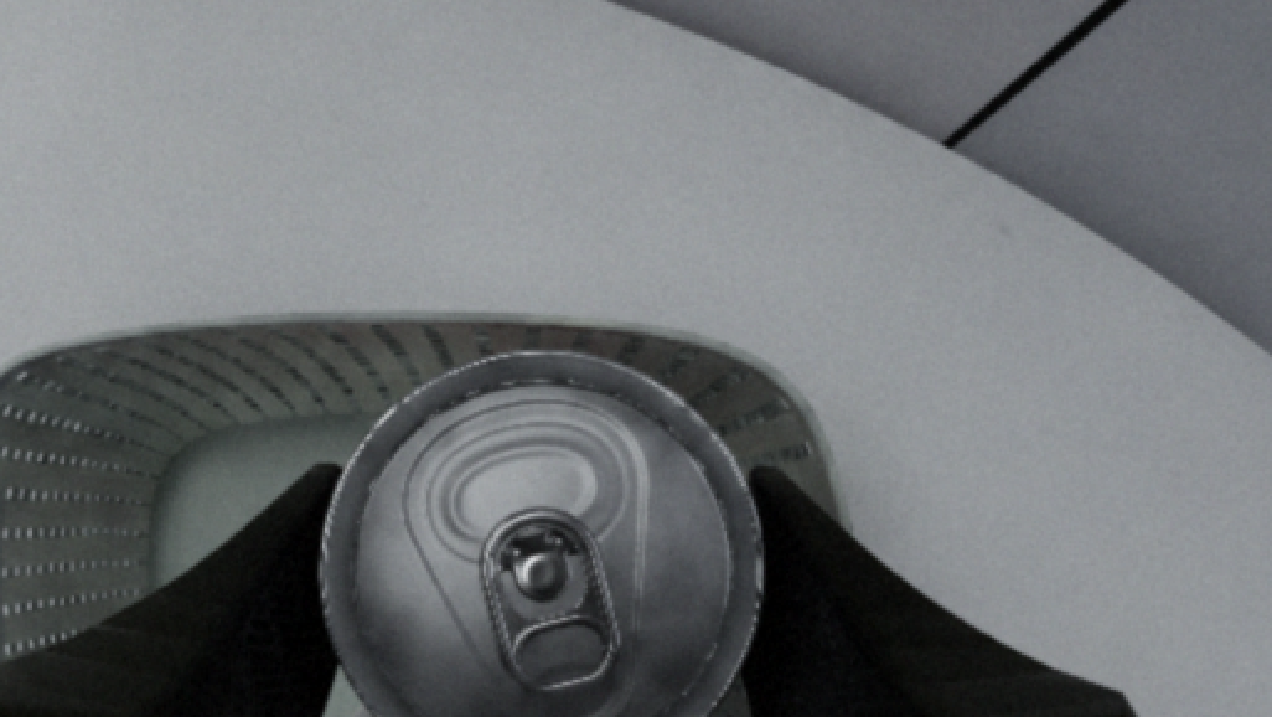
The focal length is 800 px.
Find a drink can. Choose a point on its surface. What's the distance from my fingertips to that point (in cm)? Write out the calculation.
Where the fingertips would meet: pixel (543, 513), depth ≈ 12.2 cm
Drink can: pixel (598, 549), depth ≈ 9.4 cm
Ahead = object depth - fingertip depth = 9.4 - 12.2 = -2.8 cm
Right of the fingertips ≈ 0.6 cm
Down from the fingertips ≈ 0.1 cm
Straight-line distance = sqrt(ahead^2 + right^2 + down^2) = sqrt((-2.8)^2 + 0.6^2 + 0.1^2) = 2.9 cm
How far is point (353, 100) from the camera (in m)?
0.266
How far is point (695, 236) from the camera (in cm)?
25.9
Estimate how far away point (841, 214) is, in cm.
25.9
